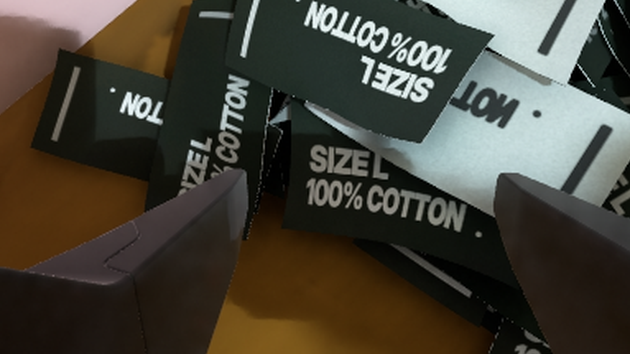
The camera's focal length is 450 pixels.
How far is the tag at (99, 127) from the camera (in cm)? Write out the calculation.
Actual size ≈ 4.4 cm
Endpoints: (89, 165), (117, 64)
Size in pixels = √((117 - 89)² + (165 - 64)²) = 105 px
Distance from the camera = focal length × actual size / size in pixels = 450 × 4.4 / 105 = 18.9 cm
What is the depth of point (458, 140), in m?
0.140
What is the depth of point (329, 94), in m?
0.153
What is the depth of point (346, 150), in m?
0.159
